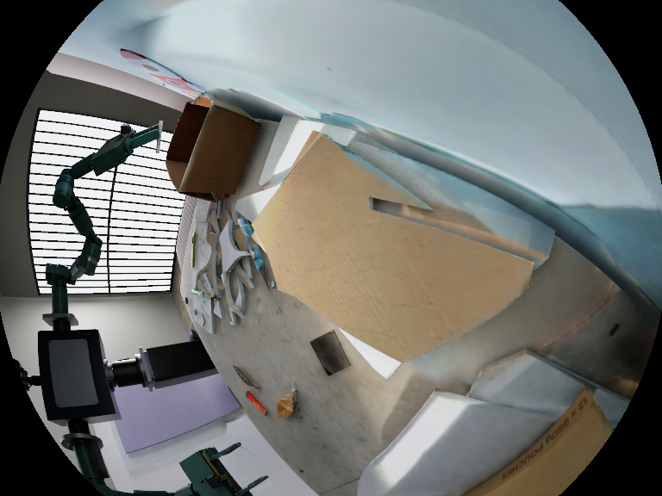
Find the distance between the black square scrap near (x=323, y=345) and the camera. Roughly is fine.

Roughly 38 cm

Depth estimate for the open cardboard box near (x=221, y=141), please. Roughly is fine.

Roughly 44 cm

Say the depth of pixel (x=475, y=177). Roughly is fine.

Roughly 27 cm

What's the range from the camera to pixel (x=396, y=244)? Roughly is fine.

Roughly 25 cm

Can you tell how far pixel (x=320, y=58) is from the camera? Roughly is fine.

Roughly 17 cm

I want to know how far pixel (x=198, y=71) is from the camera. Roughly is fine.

Roughly 31 cm

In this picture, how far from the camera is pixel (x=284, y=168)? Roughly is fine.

Roughly 44 cm

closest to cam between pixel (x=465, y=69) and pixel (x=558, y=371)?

Pixel (x=465, y=69)

